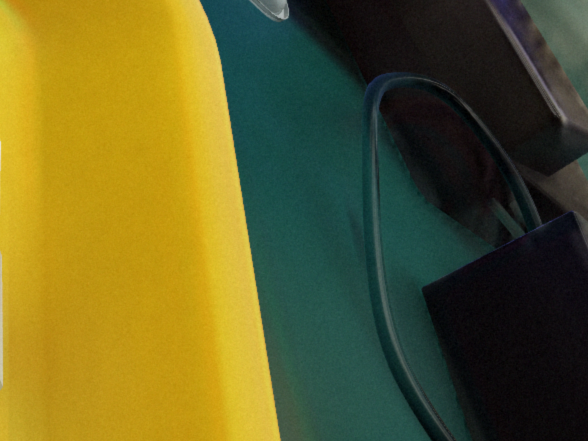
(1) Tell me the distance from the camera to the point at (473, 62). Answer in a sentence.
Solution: It's roughly 21.2 inches from the lens.
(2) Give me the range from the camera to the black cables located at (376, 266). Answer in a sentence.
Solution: The depth is 17.1 inches.
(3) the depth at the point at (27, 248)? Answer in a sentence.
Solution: The camera is 11.7 inches from the point at (27, 248).
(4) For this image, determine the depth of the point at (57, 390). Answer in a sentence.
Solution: It's roughly 10.6 inches from the lens.
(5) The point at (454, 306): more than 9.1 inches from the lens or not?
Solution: Yes.
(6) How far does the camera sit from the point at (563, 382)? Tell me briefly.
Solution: 17.5 inches or so.
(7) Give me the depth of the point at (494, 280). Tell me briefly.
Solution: Approximately 18.7 inches.
